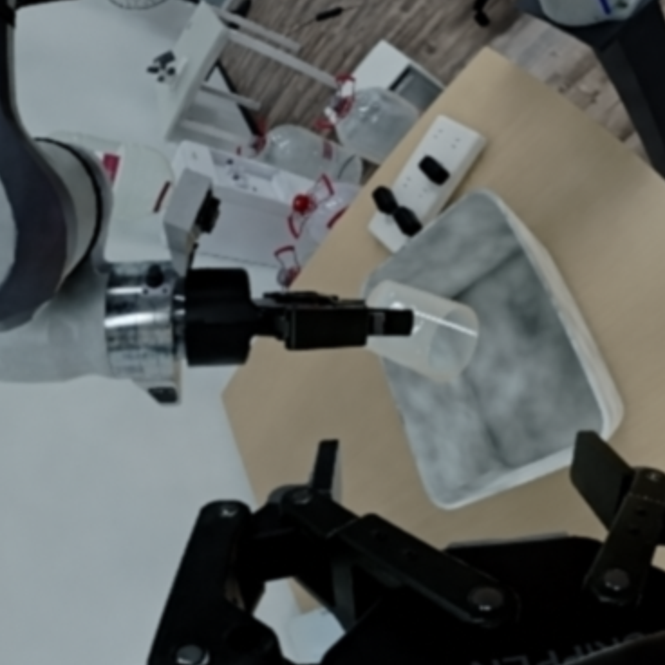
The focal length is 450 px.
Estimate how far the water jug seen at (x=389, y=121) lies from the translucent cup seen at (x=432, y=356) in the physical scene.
roughly 122.8 cm
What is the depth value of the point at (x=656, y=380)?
roughly 40.4 cm
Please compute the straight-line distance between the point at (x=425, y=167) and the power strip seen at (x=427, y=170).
roughly 0.8 cm
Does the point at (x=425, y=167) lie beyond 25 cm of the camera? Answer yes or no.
yes
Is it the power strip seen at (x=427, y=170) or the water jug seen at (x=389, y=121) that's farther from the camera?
the water jug
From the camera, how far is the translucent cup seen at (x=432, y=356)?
roughly 35.6 cm
